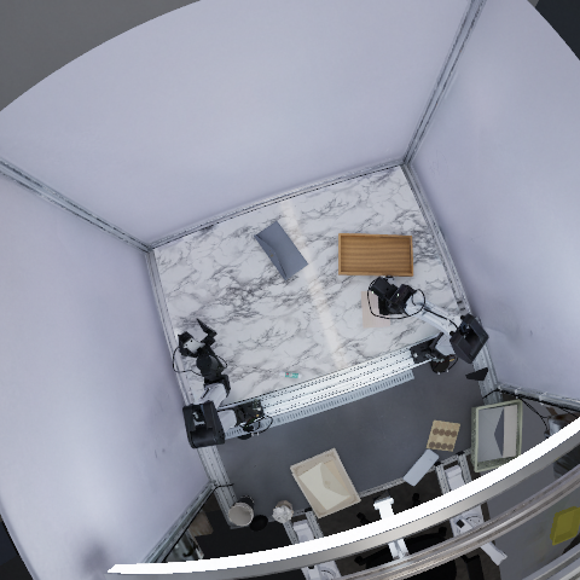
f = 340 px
For the wooden tray located at column 365, row 248, the width is 14 cm.
The actual length of the wooden tray located at column 365, row 248 is close to 27 cm.
